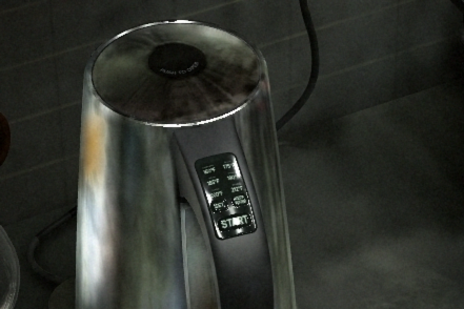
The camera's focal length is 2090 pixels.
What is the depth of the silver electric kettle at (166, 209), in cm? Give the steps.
Real span ≈ 13.7 cm
Edge pixels: (77, 209), (285, 209)
Span in the image = 285 − 77 = 208 px
Depth = focal length × real span / span in the image = 2090 × 13.7 / 208 = 137.7 cm
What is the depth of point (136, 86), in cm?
130.7
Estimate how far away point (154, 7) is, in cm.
152.3
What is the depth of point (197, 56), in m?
1.326
